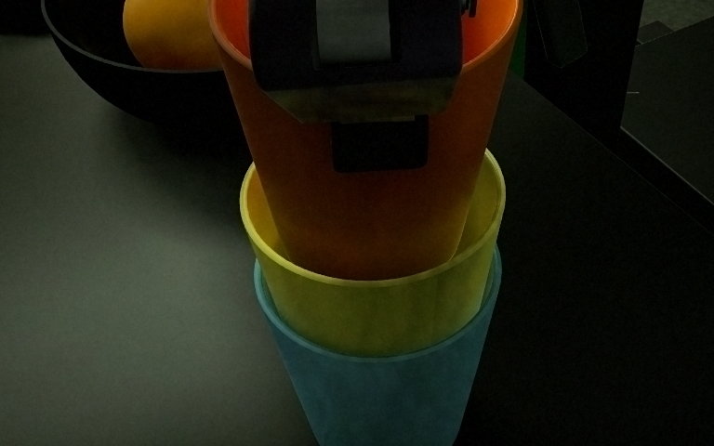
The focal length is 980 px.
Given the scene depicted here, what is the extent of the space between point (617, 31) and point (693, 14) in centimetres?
105.4

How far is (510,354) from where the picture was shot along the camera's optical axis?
0.382m

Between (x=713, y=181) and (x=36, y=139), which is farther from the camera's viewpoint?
(x=713, y=181)

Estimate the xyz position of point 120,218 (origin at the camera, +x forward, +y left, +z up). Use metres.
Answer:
(0.450, 0.108, 0.002)

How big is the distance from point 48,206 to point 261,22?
1.185ft

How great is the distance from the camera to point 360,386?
29.1 cm

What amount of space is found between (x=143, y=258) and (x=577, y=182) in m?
0.199

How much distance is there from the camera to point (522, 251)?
16.59 inches

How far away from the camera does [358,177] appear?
0.777ft

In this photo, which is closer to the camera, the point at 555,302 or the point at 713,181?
the point at 555,302

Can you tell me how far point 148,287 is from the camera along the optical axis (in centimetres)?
41.8

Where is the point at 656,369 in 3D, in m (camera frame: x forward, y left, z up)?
(0.373, -0.114, -0.056)

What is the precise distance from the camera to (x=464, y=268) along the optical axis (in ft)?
0.872

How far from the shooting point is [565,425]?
1.174ft

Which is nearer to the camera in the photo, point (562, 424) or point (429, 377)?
point (429, 377)

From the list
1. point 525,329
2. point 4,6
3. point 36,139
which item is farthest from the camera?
point 4,6

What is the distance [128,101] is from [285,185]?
222mm

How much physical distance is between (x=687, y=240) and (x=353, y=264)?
210 mm

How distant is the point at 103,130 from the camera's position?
1.631 feet

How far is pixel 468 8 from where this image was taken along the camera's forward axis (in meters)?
0.185

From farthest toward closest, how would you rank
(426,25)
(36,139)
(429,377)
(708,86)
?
(708,86) > (36,139) > (429,377) > (426,25)

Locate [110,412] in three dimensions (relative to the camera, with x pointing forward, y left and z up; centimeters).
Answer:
(37.3, 9.4, -7.2)

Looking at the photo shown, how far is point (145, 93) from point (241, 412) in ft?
0.508
